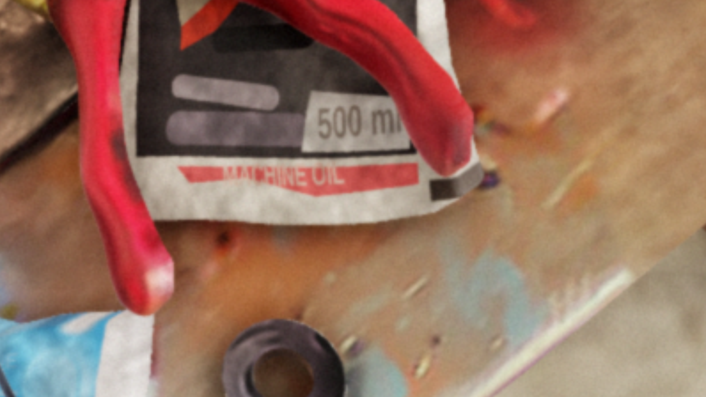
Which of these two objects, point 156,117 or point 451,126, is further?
point 156,117

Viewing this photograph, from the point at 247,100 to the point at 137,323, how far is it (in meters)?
0.079

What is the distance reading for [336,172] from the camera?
1.663 ft

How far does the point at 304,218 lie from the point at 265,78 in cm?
4.9

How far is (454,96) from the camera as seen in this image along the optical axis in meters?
0.495

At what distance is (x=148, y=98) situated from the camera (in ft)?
1.717

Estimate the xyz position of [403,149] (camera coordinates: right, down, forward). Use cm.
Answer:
(1.6, -1.5, 51.0)

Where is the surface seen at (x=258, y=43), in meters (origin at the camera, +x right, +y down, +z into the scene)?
(-0.030, -0.050, 0.526)

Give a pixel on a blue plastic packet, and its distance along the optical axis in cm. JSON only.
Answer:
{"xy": [101, 355], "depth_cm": 48.9}

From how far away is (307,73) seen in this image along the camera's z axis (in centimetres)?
52.0

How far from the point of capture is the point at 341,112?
51.4 centimetres

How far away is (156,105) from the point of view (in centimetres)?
52.2

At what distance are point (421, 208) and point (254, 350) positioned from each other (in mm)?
66

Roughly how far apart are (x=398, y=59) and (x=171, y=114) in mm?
76

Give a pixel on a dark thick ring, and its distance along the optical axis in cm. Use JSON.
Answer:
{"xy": [288, 342], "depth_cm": 49.0}

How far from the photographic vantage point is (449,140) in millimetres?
488

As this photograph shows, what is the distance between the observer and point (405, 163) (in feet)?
1.668
